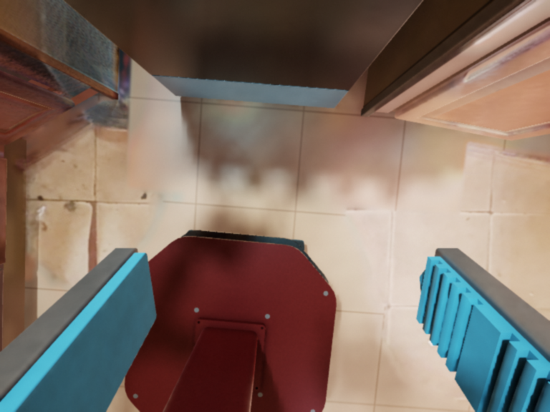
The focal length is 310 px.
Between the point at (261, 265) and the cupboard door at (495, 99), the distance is 62.1 cm.
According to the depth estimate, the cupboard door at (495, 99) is 64.0 cm from the camera.
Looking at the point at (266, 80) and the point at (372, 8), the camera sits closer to the point at (372, 8).
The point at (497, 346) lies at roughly 5.6 cm from the camera.
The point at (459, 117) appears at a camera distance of 79.8 cm.
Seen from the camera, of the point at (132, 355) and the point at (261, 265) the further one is the point at (261, 265).
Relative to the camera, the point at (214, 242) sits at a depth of 75.8 cm.
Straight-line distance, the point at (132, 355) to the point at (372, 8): 50.3 cm.
